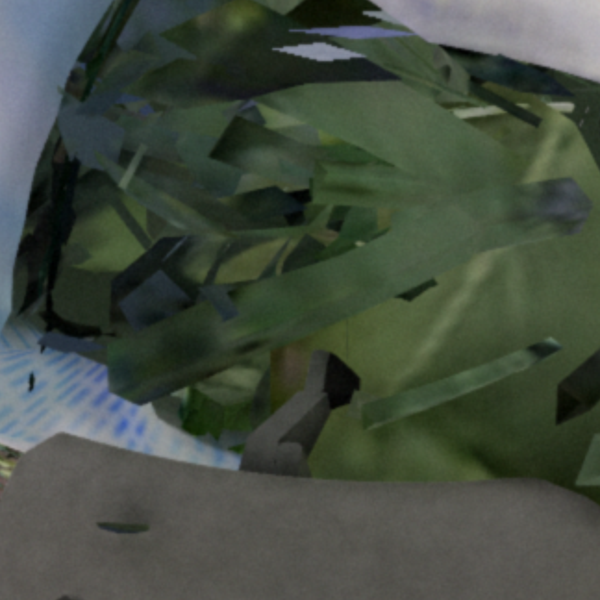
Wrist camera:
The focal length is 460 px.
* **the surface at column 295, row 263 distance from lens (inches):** 4.3
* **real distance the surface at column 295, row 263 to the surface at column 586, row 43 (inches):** 3.1
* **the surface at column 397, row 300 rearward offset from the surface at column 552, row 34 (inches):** 2.7
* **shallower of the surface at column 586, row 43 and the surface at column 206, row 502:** surface at column 586, row 43
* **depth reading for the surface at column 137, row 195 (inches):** 3.6
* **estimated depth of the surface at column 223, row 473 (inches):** 3.8
